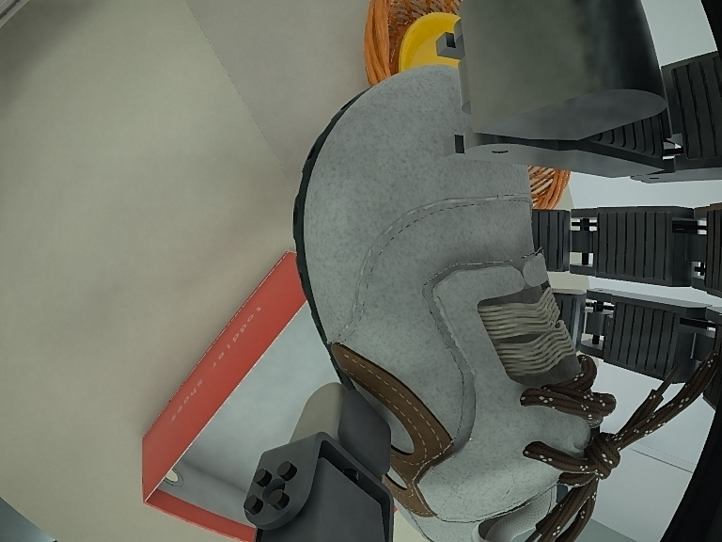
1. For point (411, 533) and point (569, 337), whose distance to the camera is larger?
Point (411, 533)
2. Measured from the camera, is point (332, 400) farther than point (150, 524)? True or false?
False
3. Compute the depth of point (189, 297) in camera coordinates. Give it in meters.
0.262 meters
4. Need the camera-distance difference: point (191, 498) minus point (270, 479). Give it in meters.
0.157 meters
